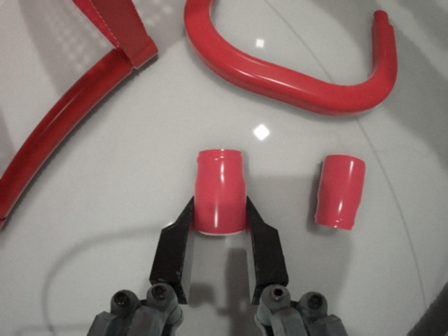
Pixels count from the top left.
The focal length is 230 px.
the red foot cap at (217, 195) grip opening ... 26 mm
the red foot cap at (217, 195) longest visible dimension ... 41 mm
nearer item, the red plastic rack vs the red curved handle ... the red plastic rack
